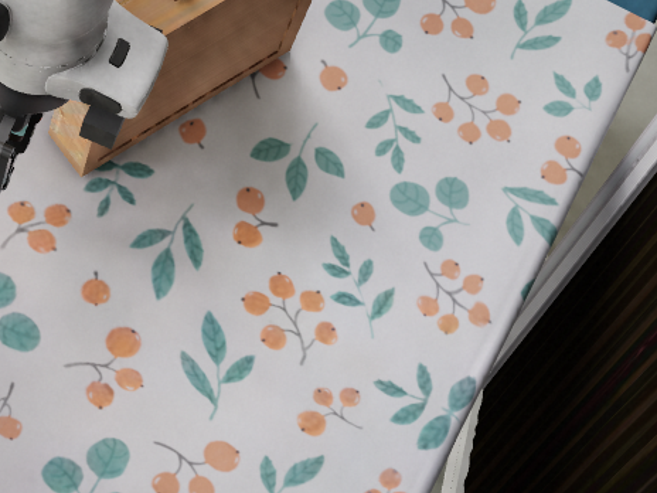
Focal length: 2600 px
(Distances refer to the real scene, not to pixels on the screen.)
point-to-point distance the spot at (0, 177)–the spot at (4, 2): 0.7 feet
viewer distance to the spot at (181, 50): 6.7 feet
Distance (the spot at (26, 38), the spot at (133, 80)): 0.3 feet
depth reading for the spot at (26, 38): 5.7 feet
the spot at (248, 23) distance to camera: 6.9 feet
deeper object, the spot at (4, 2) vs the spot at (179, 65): the spot at (179, 65)
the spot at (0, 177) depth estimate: 6.2 feet
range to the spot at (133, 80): 5.9 feet
